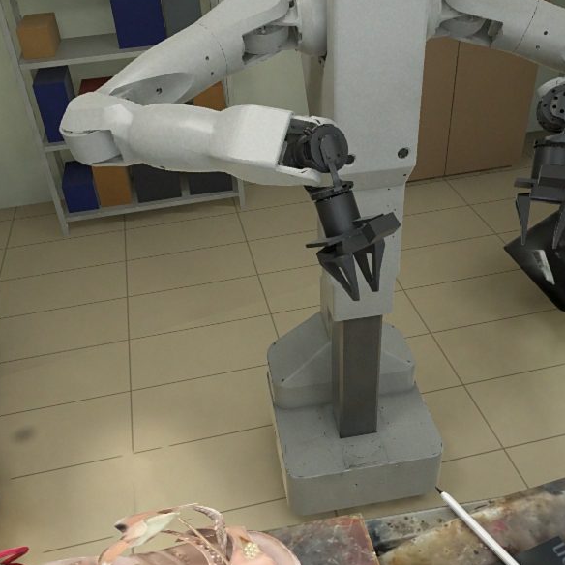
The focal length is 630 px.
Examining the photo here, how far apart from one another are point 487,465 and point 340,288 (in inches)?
39.25

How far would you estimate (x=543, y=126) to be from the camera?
3.384 feet

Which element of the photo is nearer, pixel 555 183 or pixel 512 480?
pixel 555 183

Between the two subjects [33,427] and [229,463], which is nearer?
[229,463]

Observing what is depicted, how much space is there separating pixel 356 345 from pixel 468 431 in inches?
31.18

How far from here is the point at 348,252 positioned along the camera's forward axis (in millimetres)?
883

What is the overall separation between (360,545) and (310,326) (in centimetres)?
141.3

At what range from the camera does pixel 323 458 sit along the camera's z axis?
1944 millimetres

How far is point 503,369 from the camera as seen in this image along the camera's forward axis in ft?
8.353

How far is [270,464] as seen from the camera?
2.231 m

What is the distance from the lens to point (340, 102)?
4.174ft

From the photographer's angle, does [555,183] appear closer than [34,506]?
Yes

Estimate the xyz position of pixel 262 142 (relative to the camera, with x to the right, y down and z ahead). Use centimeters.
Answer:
(-2.8, -19.8, 89.5)

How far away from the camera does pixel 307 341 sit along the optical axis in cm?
209.9

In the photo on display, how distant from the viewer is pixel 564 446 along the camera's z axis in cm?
222.6

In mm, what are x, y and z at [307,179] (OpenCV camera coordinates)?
(35, -144, 885)

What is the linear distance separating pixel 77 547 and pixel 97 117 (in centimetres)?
152.3
